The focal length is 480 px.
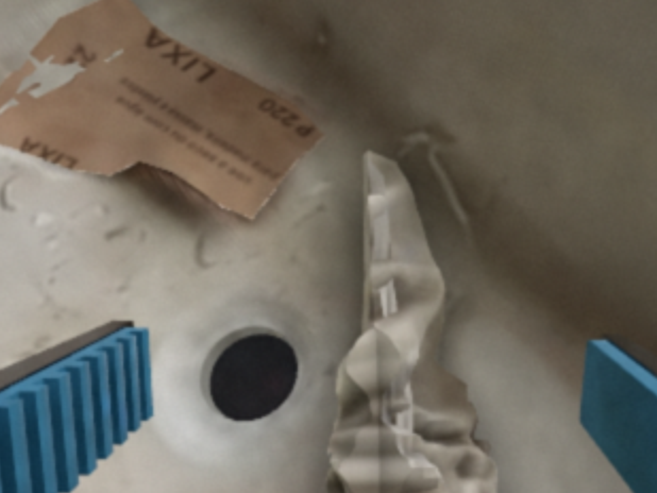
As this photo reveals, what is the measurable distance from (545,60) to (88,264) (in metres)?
0.190

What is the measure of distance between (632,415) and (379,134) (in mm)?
167

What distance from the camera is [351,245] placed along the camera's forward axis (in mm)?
200

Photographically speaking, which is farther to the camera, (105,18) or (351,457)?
(105,18)

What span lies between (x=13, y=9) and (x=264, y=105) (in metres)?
0.119

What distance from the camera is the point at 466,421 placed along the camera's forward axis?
0.501ft

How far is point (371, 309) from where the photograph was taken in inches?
5.88

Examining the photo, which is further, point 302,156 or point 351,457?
point 302,156

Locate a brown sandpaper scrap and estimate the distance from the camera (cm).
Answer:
(171,92), 24.5 cm

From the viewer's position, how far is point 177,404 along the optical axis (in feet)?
0.626

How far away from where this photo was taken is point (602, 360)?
0.233 feet

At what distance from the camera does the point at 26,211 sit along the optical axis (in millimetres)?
228

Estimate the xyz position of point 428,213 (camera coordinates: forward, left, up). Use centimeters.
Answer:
(19.6, -4.2, 1.3)

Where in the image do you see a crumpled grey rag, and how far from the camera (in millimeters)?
[388,474], 125 millimeters

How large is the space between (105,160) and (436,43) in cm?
15.1

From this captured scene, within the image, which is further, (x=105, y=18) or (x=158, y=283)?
(x=105, y=18)

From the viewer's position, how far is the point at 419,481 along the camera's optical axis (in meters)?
0.121

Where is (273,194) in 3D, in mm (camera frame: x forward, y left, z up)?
(217, 22, 22)

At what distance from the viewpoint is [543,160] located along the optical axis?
0.506 ft
